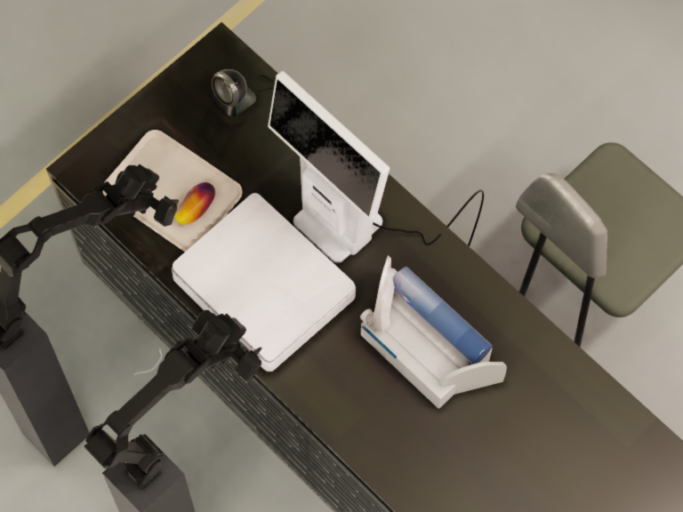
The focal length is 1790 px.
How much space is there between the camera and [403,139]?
5.627m

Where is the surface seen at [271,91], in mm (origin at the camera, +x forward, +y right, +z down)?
(4780, -186, -440)

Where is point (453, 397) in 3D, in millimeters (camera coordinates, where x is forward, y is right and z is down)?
(4447, 279, 352)

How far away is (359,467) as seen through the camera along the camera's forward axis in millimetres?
4378

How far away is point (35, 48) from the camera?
18.869ft

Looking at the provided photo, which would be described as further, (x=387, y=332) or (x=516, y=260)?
(x=516, y=260)

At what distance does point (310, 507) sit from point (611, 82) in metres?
1.679

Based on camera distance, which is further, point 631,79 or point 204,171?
point 631,79

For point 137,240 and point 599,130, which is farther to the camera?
point 599,130

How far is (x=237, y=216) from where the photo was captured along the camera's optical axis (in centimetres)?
453.5

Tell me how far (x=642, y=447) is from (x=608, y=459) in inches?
3.53

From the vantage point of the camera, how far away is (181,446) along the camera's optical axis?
17.182 feet

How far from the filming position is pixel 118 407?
5283 mm

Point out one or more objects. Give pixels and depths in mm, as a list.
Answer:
- white checkout terminal (336, 178): 4180 mm
- mango (196, 197): 4590 mm
- black barcode scanner (229, 94): 4659 mm
- white scale (286, 281): 4467 mm
- grey chair (622, 243): 5000 mm

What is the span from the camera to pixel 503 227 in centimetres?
551.0

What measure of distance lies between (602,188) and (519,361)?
0.794 metres

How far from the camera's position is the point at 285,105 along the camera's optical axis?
415.0 cm

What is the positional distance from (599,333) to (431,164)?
749mm
